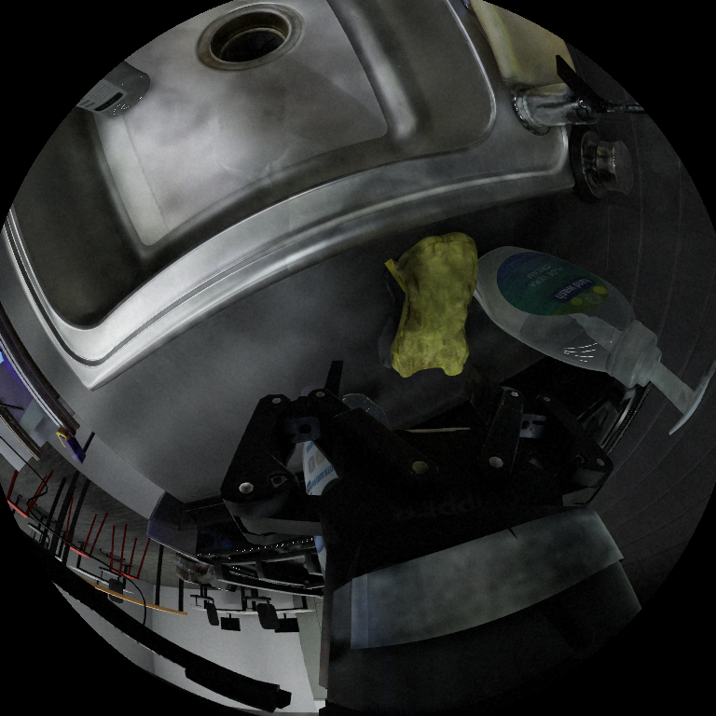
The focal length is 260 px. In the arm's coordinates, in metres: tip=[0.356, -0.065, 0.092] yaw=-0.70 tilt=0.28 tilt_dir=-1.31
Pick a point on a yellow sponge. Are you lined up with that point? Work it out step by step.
Yellow sponge: at (435, 303)
Spot straight below the gripper: (399, 359)
Offset right in the picture: about 0.022 m
Offset up in the picture: about 0.039 m
Picture right, in the arm's axes = (cos(yaw), sin(yaw)) = (cos(-0.70), sin(-0.70)) = (0.765, -0.644)
Picture up, in the arm's axes = (-sin(yaw), cos(yaw)) = (0.644, 0.765)
Move = offset right * picture right + offset up * picture up = 0.022 * (0.765, -0.644) + 0.039 * (0.644, 0.765) = (0.042, 0.016) m
Goal = tip + move = (0.356, -0.065) + (0.042, 0.016) = (0.398, -0.049) m
Distance to move = sqrt(0.042^2 + 0.016^2) = 0.045 m
Lined up (within 0.02 m)? 0.045 >= 0.02, so no
